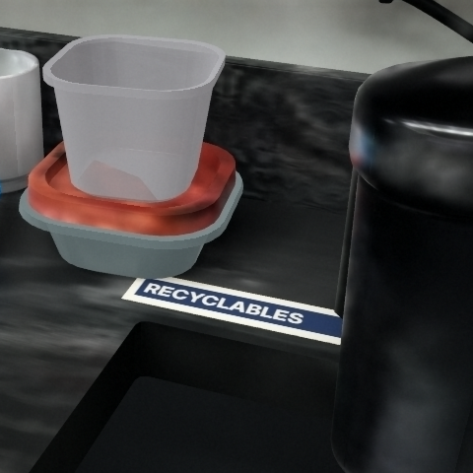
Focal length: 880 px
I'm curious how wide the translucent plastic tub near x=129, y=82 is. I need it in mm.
90 mm.
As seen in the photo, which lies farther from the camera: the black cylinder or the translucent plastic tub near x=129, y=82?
The translucent plastic tub.
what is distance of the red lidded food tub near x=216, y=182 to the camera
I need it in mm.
558 mm.
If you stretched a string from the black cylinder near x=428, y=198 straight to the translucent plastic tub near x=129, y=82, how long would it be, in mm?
322 mm.
